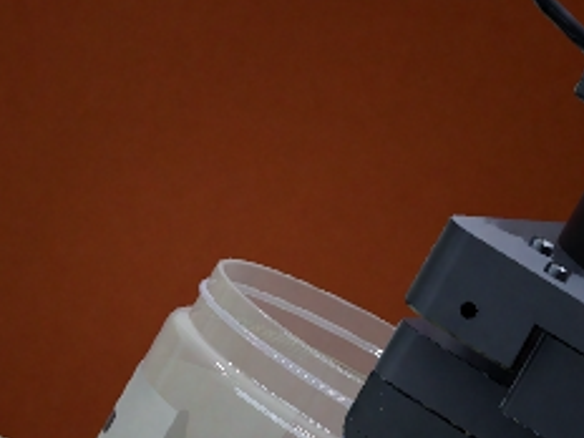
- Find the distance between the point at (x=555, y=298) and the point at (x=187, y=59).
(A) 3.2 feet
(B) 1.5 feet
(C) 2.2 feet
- A
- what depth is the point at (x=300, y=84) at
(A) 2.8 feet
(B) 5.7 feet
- B
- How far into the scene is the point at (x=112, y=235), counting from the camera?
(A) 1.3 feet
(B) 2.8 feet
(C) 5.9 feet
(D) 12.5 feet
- C
